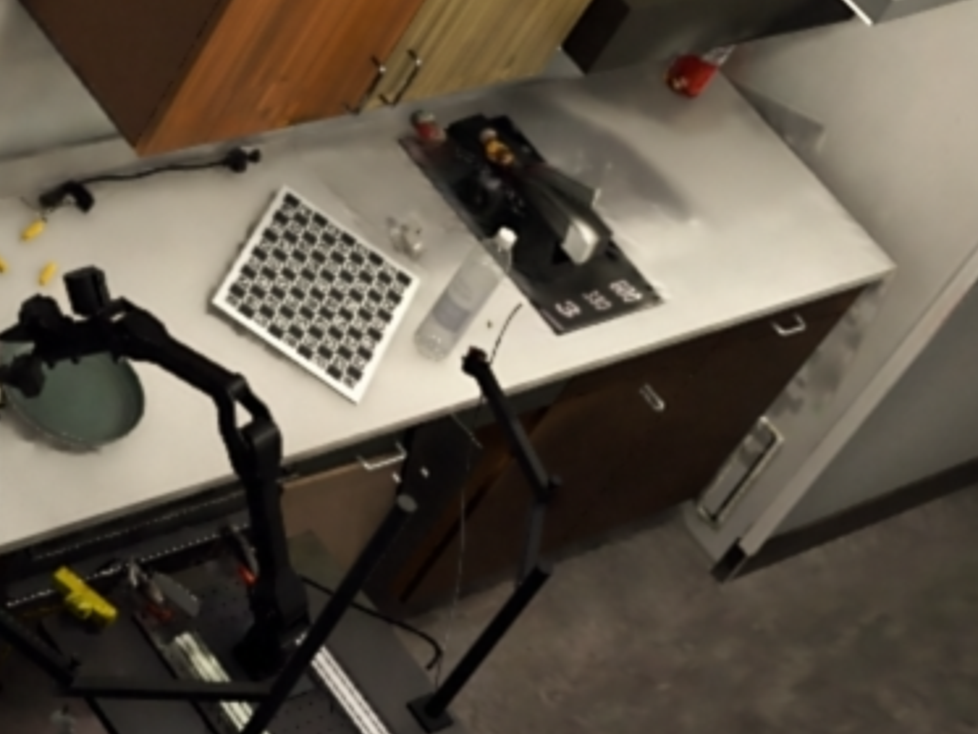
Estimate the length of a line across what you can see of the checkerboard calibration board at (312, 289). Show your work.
Real size ≈ 29.7 cm
Edge pixels: (246, 243), (387, 342)
Size in the image = sqrt((387 - 246)^2 + (342 - 243)^2) = 172 px
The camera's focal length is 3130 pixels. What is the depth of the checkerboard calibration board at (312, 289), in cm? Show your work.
Depth = focal length * real size / size in the image = 3130 * 29.7 / 172 = 540.5 cm
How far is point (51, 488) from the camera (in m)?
4.816
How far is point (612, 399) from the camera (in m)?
5.902
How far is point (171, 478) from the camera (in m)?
4.943
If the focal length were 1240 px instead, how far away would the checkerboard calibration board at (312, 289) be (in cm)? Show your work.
Depth = focal length * real size / size in the image = 1240 * 29.7 / 172 = 214.1 cm
